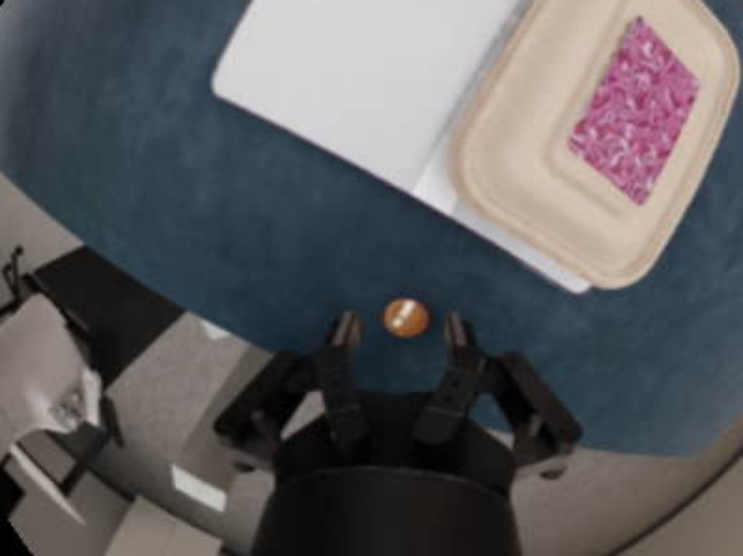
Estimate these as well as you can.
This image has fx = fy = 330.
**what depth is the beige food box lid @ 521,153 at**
The beige food box lid @ 521,153 sits about 14.2 cm away.

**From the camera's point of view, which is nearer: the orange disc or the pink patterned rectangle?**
Should be the pink patterned rectangle.

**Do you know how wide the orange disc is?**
It measures about 2.9 cm.

